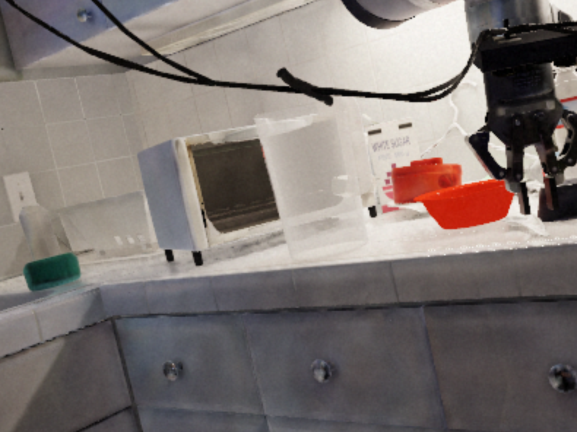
Query: Need depth of pixel column 56, row 48 from the camera. Use feet.
Result: 5.9
Query: Determine whether the red bowl at column 450, row 200 is positioned farther from the camera than the toaster oven at column 203, row 197.
Result: nope
Query: Checking: how far is pixel column 417, row 62 from my camera right now in feet?
Result: 5.1
